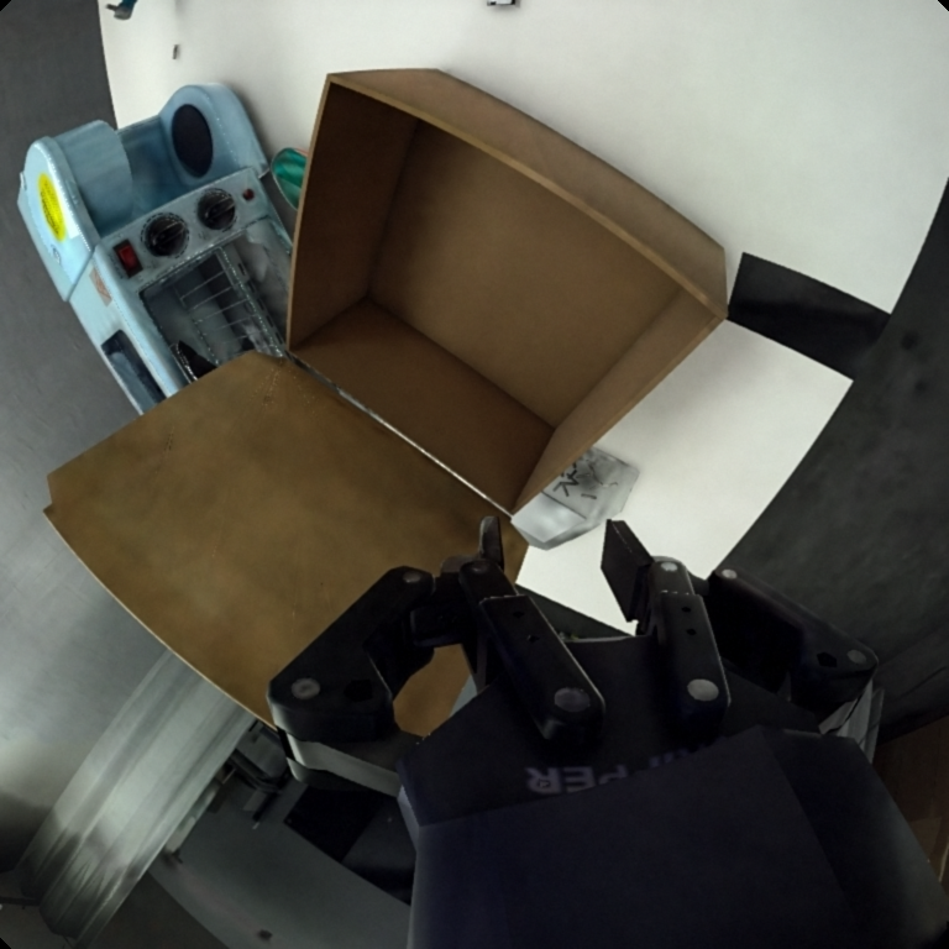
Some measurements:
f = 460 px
Q1. Which way must you shift to be aligned with the brown cardboard box located at column 455, row 215: left or right? Return JSON.
A1. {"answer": "left"}

Q2. Need the vertical delta between the gripper's pointing axis and the brown cardboard box located at column 455, row 215 in end-effector coordinates. Use meters. Round it. Return JSON. Count up as positive.
A2. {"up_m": 0.17}

Q3. Sideways, where's the surface at column 131, row 300 compared to the fingertips, in meters? Round it. Return JSON. Use signs: + is right.
A3. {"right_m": -0.30}

Q4. To line the hand up with the surface at column 446, row 662, how far left or right, and how far up or down, in meters? Round it. Return JSON. Count right and up as positive.
A4. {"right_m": -0.05, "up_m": -0.10}

Q5. How far do I shift left or right to line up with the surface at column 433, row 213, in meters? Round it. Return JSON. Use signs: + is right.
A5. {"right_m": -0.06}

Q6. Gripper vs the surface at column 131, row 300 in the camera picture: move up or move down to point straight at it? Return JSON.
A6. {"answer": "up"}

Q7. how far do the fingers have to go forward to get to the brown cardboard box located at column 455, row 215
Use meters. Round it. Return JSON.
A7. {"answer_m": 0.20}

